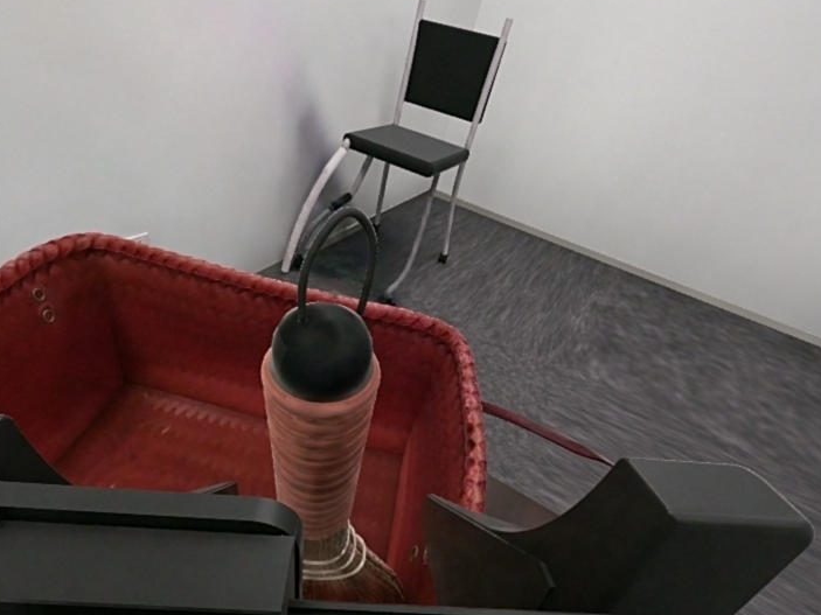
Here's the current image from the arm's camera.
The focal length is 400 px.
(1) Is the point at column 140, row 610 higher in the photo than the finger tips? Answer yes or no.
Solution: No.
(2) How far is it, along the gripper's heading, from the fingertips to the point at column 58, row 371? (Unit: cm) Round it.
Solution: 19 cm.
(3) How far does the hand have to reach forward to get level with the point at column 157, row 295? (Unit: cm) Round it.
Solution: 25 cm.
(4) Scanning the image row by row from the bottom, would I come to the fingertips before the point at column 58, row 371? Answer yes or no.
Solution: Yes.
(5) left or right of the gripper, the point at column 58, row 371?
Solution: Left.
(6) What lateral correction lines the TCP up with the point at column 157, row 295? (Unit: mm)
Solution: Left 183 mm.
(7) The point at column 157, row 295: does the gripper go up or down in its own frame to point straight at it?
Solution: Down.
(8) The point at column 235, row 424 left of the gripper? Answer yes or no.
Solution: Yes.
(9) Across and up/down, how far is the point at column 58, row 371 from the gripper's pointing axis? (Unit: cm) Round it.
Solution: Left 26 cm, down 6 cm.
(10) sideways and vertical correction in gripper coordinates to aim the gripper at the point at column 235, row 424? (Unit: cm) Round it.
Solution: Left 13 cm, down 16 cm.
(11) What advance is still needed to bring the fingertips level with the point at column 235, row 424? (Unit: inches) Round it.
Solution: 9 in.
